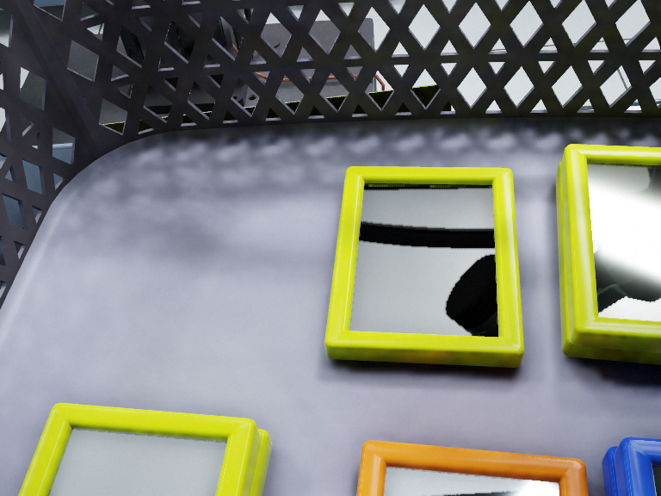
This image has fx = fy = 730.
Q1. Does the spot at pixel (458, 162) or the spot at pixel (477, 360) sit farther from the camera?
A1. the spot at pixel (458, 162)

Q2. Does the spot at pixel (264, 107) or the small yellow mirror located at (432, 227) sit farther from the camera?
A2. the spot at pixel (264, 107)

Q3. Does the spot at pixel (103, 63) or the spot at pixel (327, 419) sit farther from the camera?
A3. the spot at pixel (103, 63)

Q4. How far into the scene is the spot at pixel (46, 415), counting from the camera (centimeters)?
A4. 15.7 centimeters

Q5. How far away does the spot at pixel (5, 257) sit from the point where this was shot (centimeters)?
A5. 17.6 centimeters

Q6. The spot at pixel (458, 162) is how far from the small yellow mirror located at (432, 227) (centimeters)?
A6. 2.7 centimeters

